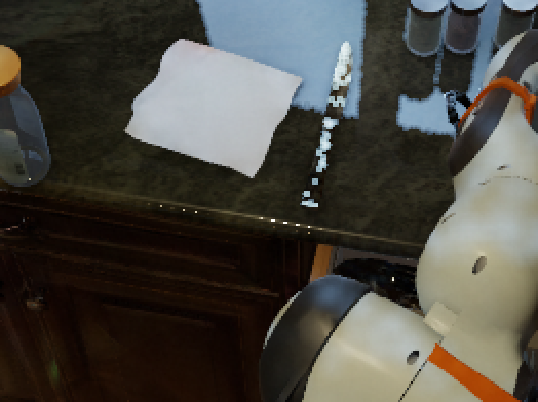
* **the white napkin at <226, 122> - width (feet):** 0.5
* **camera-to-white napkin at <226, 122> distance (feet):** 5.1
